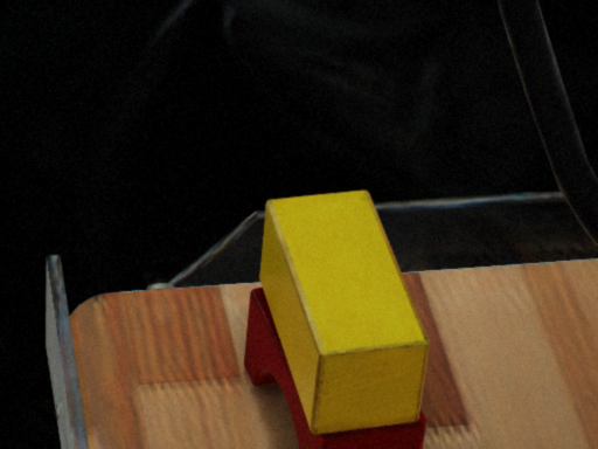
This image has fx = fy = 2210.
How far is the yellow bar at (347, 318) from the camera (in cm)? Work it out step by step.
Real size ≈ 6.6 cm
Endpoints: (306, 195), (383, 425)
Size in the image = √((383 − 306)² + (425 − 195)²) = 243 px
Distance from the camera = focal length × real size ÷ size in the image = 2210 × 6.6 ÷ 243 = 60.0 cm
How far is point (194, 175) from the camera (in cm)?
79.4
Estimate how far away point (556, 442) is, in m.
0.610
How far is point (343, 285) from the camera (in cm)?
56.3
